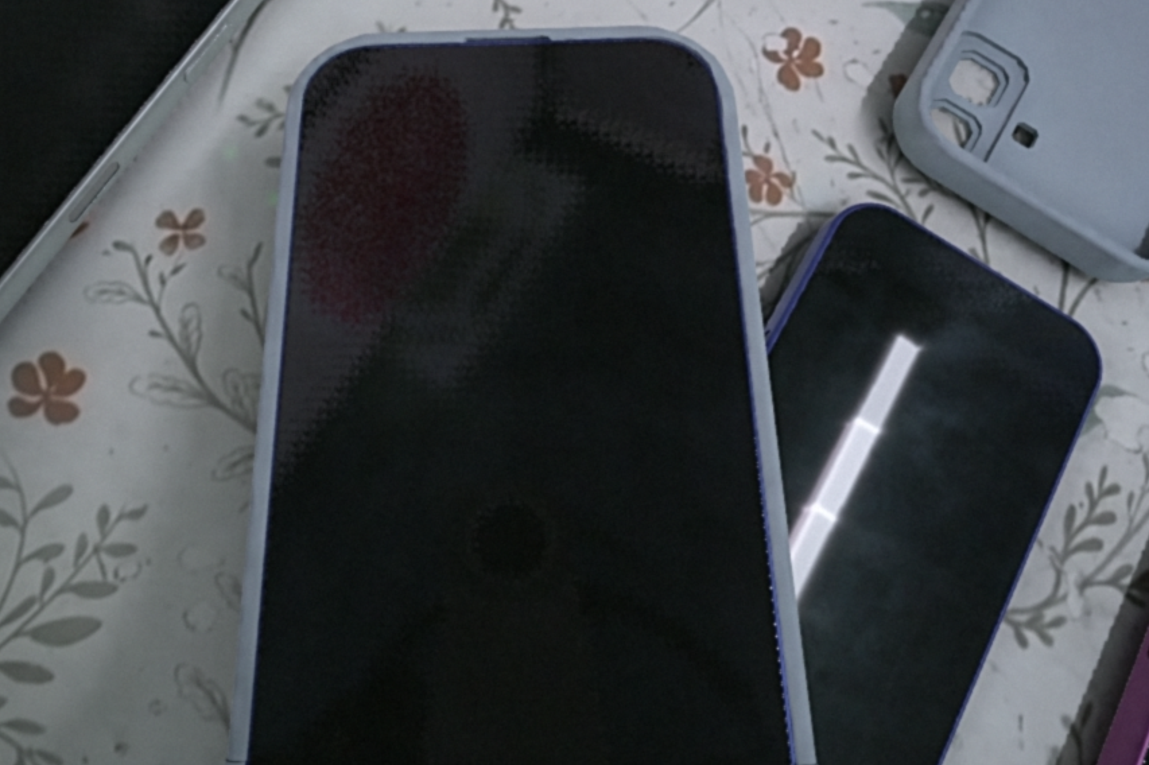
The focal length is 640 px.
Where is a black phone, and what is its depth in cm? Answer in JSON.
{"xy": [527, 259], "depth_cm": 9.9}
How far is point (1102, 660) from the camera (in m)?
0.143
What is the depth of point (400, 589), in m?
0.087
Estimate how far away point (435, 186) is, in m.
0.103
